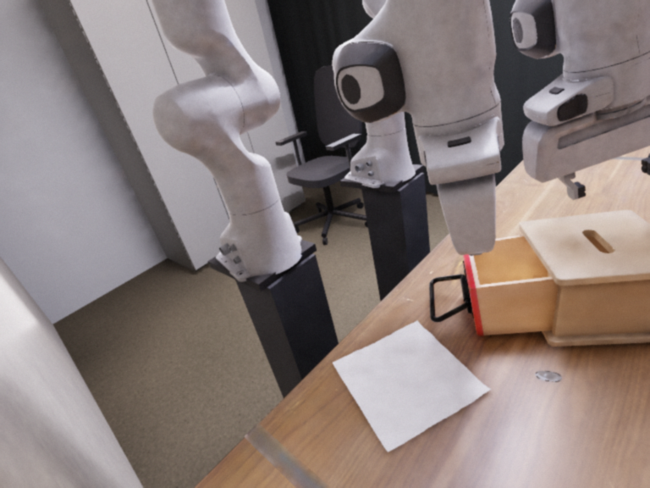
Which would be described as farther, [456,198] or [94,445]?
[94,445]

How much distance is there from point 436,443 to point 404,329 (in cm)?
17.8

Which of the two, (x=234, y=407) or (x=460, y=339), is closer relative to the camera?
(x=460, y=339)

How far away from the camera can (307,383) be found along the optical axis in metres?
0.512

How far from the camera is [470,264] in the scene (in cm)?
52.4

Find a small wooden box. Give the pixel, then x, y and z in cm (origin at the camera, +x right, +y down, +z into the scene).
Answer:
(612, 259), at (35.0, 1.9, 43.7)

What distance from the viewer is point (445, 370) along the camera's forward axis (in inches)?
18.90

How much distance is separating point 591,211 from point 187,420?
64.18 inches

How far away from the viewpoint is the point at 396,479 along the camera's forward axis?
380 mm

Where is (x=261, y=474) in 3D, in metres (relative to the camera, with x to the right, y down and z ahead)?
(-0.073, 0.266, 0.415)

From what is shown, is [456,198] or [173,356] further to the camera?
[173,356]

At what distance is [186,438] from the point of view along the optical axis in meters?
1.478

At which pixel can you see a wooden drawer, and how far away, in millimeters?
(504, 278), 586 millimeters

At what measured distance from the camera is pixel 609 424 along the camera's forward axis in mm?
384

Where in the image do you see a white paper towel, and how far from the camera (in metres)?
(386, 382), 0.483 metres

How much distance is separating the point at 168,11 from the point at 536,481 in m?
0.754

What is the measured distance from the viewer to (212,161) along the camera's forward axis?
0.634 metres

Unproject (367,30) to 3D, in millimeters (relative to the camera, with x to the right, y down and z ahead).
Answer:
(44, -221, 372)

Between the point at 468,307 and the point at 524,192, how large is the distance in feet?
1.594

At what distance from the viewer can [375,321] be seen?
1.938ft
